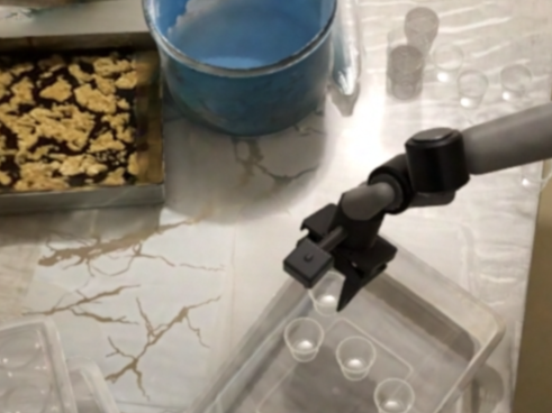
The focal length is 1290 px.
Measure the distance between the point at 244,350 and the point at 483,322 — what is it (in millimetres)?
293

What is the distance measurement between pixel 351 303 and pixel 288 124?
278 millimetres

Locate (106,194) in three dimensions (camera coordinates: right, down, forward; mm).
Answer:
(-217, -15, 1677)

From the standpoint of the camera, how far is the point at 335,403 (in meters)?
1.553

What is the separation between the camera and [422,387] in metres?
1.560

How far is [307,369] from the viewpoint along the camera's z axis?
1.577m

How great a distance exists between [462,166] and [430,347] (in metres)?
0.311

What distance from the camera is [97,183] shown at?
170.5 centimetres

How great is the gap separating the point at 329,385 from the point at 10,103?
59.1 cm

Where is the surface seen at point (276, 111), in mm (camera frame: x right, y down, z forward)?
(0, -125, 1714)

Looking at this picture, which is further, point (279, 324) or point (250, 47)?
point (250, 47)

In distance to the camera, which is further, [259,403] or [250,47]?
[250,47]

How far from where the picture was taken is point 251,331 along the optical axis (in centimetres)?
154.0

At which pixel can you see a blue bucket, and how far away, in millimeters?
(236,70), 1615 millimeters

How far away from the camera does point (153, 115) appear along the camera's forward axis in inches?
69.21

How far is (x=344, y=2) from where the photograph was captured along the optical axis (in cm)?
181.6

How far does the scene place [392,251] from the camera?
4.892ft
